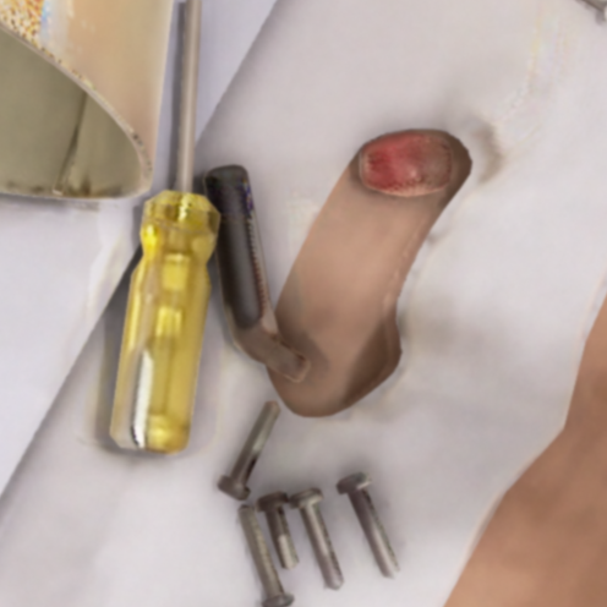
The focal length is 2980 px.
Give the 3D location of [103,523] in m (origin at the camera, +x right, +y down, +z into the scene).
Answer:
(-0.039, 0.043, 0.583)

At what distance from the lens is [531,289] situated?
593mm

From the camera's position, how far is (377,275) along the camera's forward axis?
59.4cm

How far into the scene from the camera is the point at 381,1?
59.8 centimetres

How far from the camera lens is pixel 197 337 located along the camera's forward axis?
1.886 feet

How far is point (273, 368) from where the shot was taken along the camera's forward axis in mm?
586

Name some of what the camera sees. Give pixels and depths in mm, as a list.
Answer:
- small reddish block [395, 173]: 588 mm
- small yellow handled screwdriver [156, 422]: 571 mm

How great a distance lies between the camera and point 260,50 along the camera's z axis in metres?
0.595

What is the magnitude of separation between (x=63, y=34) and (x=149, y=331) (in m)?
0.106

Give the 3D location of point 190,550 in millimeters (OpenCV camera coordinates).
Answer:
(-22, 48, 584)

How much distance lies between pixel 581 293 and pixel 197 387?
0.079 m

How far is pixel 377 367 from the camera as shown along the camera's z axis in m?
0.592

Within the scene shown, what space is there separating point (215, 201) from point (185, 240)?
0.015 meters

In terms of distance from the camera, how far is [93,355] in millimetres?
587

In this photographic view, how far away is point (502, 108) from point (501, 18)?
1.9 cm
